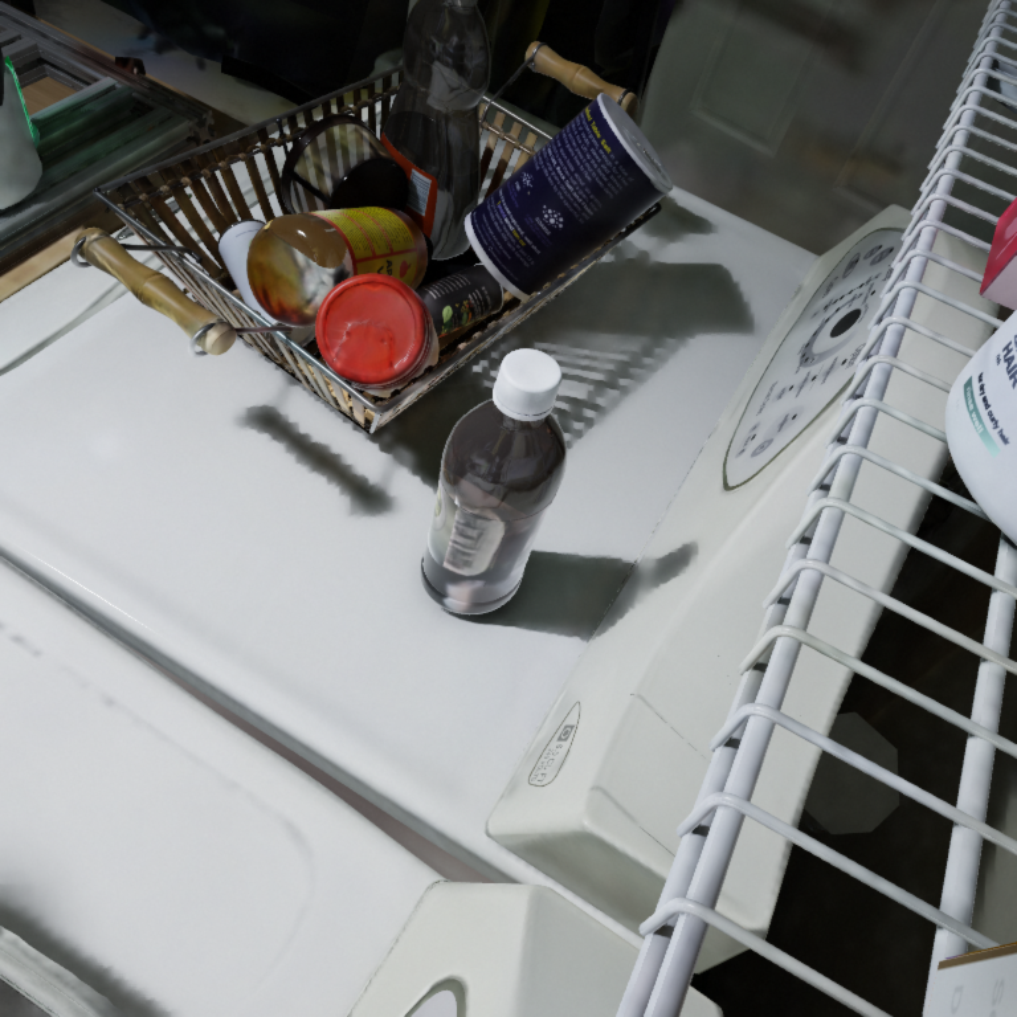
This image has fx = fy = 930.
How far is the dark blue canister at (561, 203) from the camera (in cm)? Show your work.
Real span ≈ 15.2 cm
Edges: (485, 267), (644, 135)
Span in pixels = √((644 - 485)² + (267 - 135)²) = 207 px
Distance = focal length × real span / span in pixels = 930 × 15.2 / 207 = 68.3 cm
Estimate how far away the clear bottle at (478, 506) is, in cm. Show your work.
Real span ≈ 6.1 cm
Edges: (437, 496), (542, 522)
Span in pixels = √((542 - 437)² + (522 - 496)²) = 108 px
Distance = focal length × real span / span in pixels = 930 × 6.1 / 108 = 52.5 cm
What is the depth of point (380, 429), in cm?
66.1
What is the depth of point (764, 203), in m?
2.111
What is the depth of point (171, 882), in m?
0.451
